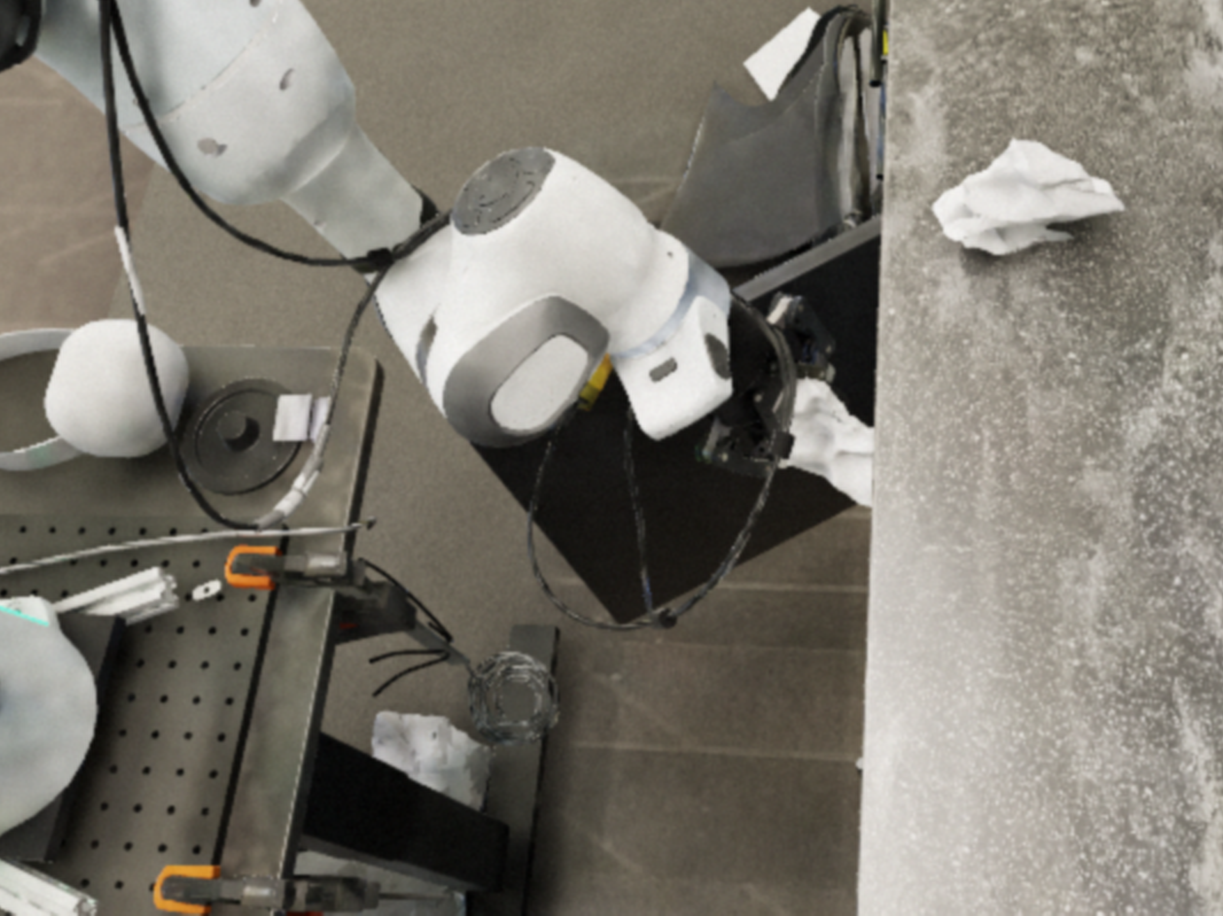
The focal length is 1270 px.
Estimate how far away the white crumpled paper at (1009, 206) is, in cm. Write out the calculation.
True size ≈ 10.0 cm
Edges: (952, 238), (1082, 167)
Size in the image = √((1082 − 952)² + (238 − 167)²) = 148 px
Depth = focal length × true size / size in the image = 1270 × 10.0 / 148 = 85.8 cm
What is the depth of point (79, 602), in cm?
92.5
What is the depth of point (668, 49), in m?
2.17
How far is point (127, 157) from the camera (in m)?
2.25
